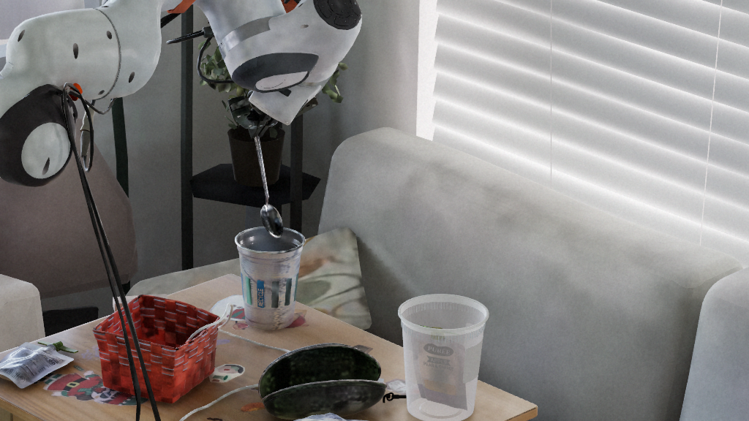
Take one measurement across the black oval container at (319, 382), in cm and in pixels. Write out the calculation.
Real span ≈ 16.3 cm
Edges: (259, 394), (381, 370)
Apparent span = √((381 - 259)² + (394 - 370)²) = 124 px
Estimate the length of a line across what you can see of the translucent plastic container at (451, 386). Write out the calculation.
Real span ≈ 9.8 cm
Edges: (403, 357), (480, 357)
Apparent span = 480 - 403 = 77 px
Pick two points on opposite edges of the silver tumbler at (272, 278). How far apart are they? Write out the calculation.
Real span ≈ 7.9 cm
Edges: (241, 278), (298, 278)
Apparent span = 298 - 241 = 57 px
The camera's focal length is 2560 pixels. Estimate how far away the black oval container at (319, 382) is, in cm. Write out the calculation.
Distance from the camera = focal length · real span / apparent span = 2560 · 16.3 / 124 = 336.5 cm
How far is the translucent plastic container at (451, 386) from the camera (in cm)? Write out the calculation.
Distance from the camera = focal length · real span / apparent span = 2560 · 9.8 / 77 = 325.8 cm
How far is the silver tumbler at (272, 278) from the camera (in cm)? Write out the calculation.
Distance from the camera = focal length · real span / apparent span = 2560 · 7.9 / 57 = 354.8 cm
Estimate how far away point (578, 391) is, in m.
4.400
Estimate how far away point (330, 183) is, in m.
4.843
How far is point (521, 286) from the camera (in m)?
4.494
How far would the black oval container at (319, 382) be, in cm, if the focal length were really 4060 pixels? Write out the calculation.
Distance from the camera = focal length · real span / apparent span = 4060 · 16.3 / 124 = 533.7 cm
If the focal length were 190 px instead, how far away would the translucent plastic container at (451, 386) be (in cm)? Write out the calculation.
Distance from the camera = focal length · real span / apparent span = 190 · 9.8 / 77 = 24.2 cm
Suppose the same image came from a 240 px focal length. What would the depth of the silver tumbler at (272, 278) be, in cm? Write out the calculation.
Distance from the camera = focal length · real span / apparent span = 240 · 7.9 / 57 = 33.3 cm
